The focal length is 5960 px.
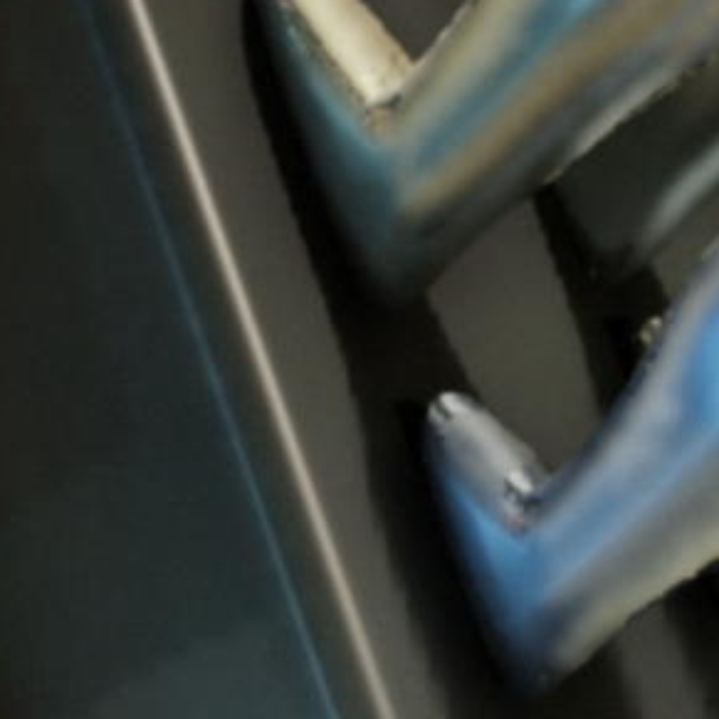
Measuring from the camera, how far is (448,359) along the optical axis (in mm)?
583

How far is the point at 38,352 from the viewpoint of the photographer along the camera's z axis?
601 mm

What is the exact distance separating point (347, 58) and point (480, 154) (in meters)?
0.027

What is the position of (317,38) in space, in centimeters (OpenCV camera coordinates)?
(-0.4, -3.1, 58.0)

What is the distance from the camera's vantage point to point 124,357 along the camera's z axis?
587 millimetres

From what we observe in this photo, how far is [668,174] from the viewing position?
0.581 m

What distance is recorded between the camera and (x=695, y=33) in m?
0.534

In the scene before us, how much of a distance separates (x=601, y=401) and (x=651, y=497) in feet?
0.180

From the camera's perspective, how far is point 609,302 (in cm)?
59.7

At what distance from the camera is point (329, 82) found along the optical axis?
0.577 meters

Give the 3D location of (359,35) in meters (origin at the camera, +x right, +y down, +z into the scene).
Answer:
(0.000, -0.032, 0.581)

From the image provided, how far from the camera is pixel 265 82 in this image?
0.590 metres

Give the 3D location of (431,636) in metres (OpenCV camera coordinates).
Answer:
(0.007, 0.026, 0.564)

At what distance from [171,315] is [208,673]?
35mm

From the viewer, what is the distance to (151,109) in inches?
22.95
